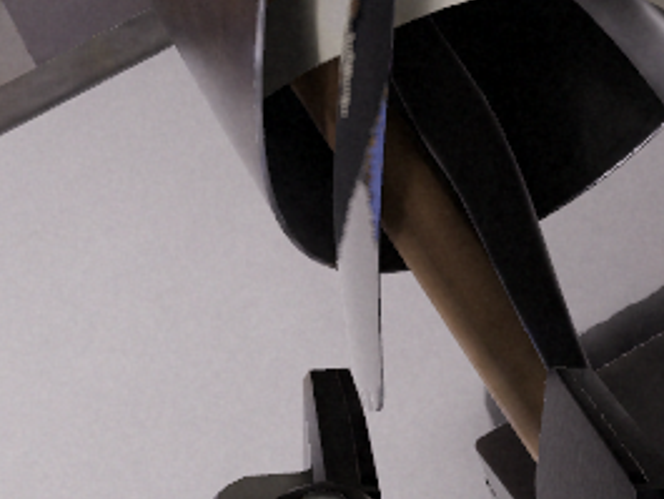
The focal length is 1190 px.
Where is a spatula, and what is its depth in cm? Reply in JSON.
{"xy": [372, 114], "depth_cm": 20.5}
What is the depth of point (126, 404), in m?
0.452
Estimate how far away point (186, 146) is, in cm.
39.8
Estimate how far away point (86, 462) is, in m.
0.461
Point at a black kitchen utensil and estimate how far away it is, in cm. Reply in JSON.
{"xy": [497, 194], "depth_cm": 25.6}
